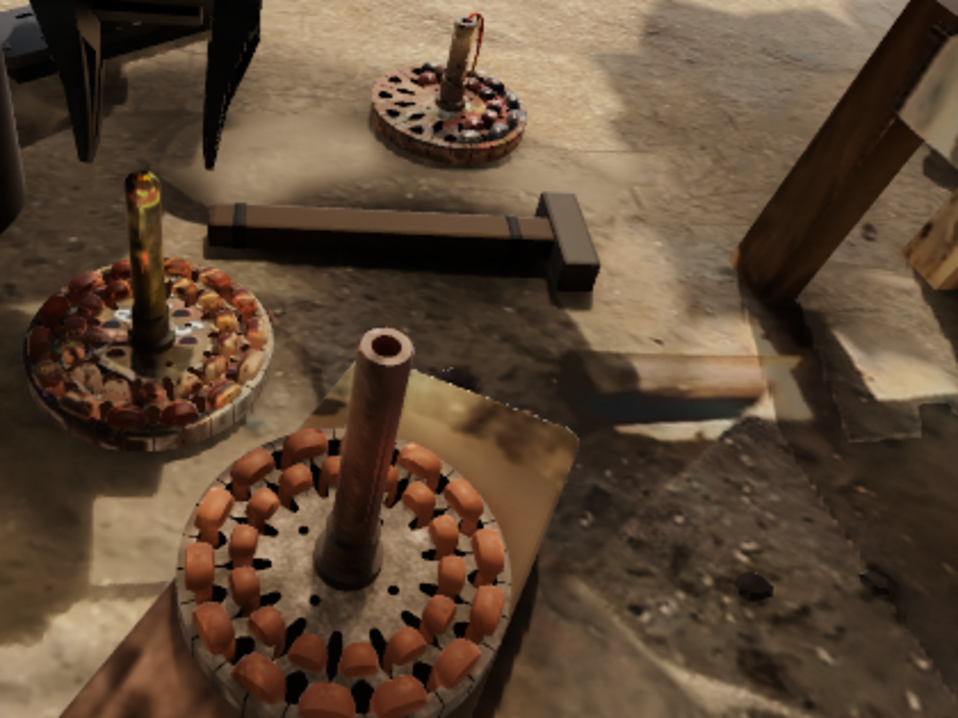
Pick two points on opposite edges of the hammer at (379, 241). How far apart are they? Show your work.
Actual size ≈ 25.3 cm
Edge pixels: (207, 241), (593, 241)
Size in the image = 593 - 207 = 386 px
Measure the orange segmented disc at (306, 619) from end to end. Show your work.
Actual size ≈ 12.1 cm
Edge pixels: (223, 701), (458, 474)
Size in the image = √((458 - 223)² + (701 - 474)²) = 327 px
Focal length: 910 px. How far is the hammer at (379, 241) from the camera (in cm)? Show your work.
Depth = focal length × actual size / size in the image = 910 × 25.3 / 386 = 59.6 cm
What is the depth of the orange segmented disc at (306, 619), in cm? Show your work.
Depth = focal length × actual size / size in the image = 910 × 12.1 / 327 = 33.7 cm
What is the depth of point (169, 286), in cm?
54.5
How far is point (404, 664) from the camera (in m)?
0.311
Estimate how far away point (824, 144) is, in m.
0.567
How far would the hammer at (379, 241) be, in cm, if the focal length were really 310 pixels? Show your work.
Depth = focal length × actual size / size in the image = 310 × 25.3 / 386 = 20.3 cm
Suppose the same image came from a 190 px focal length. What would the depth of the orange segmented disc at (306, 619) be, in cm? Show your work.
Depth = focal length × actual size / size in the image = 190 × 12.1 / 327 = 7.0 cm
